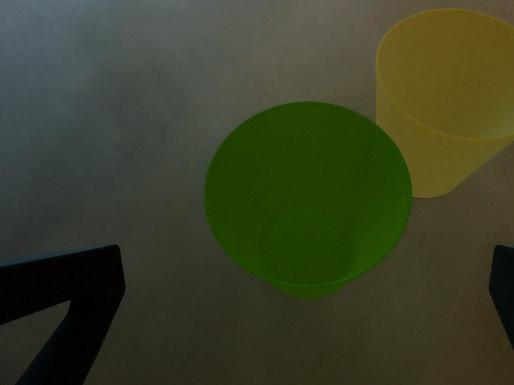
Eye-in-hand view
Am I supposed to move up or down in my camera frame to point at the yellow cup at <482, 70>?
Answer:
up
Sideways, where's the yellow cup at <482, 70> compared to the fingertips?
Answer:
0.094 meters to the right
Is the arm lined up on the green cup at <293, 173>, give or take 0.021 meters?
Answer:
yes
